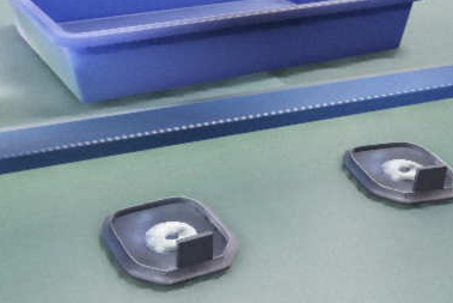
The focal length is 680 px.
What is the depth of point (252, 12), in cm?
51.8
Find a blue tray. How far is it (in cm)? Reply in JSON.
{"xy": [92, 46], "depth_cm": 46.5}
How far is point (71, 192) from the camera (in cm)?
40.3
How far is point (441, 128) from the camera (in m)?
0.490
